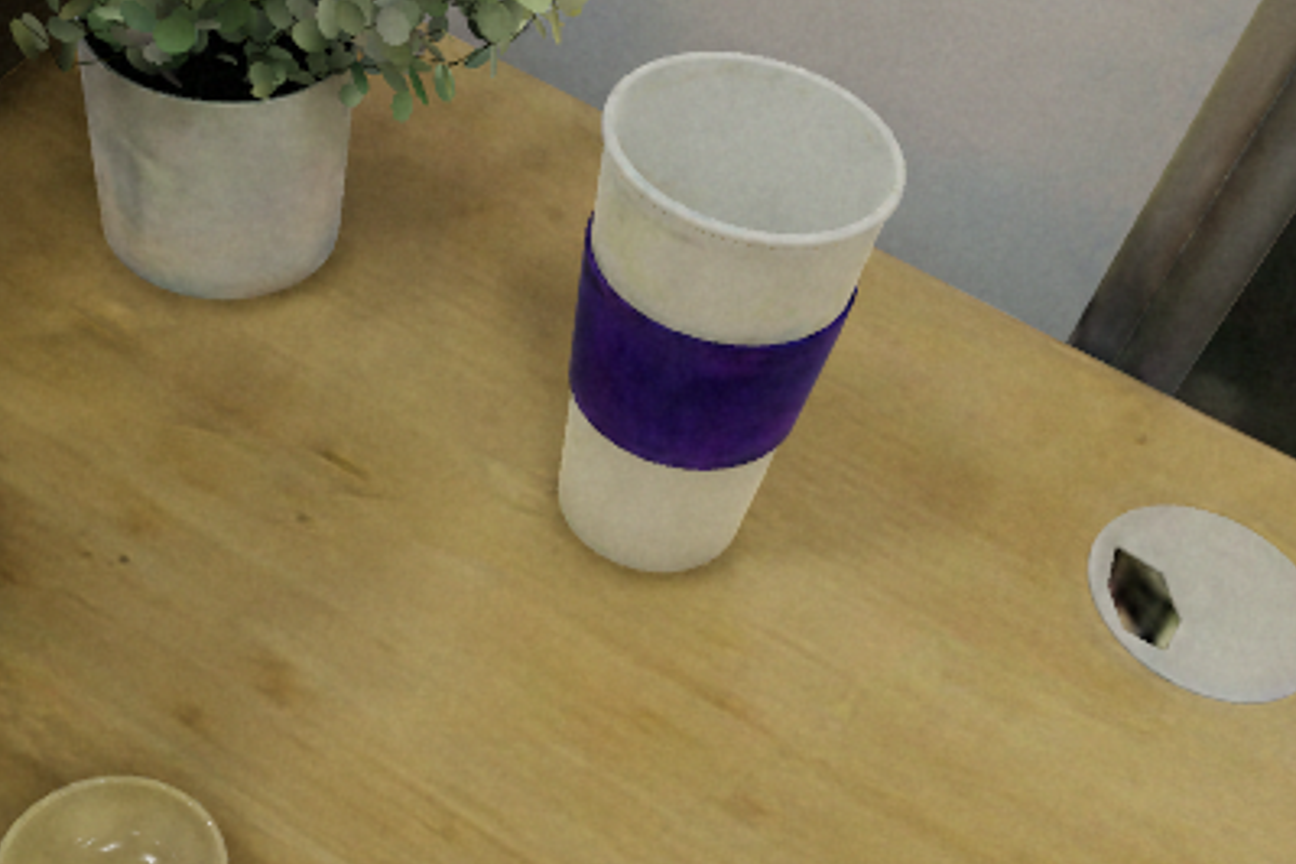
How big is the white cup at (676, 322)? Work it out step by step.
Actual size ≈ 17.0 cm
Endpoints: (579, 538), (792, 65)
Apparent size = √((792 − 579)² + (538 − 65)²) = 519 px
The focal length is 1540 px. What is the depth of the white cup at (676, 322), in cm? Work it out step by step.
Distance from the camera = focal length × actual size ÷ apparent size = 1540 × 17.0 ÷ 519 = 50.4 cm
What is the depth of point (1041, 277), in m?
0.704
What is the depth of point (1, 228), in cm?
60.7
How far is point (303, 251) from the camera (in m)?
0.597
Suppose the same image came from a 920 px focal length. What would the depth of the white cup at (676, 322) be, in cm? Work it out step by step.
Distance from the camera = focal length × actual size ÷ apparent size = 920 × 17.0 ÷ 519 = 30.1 cm
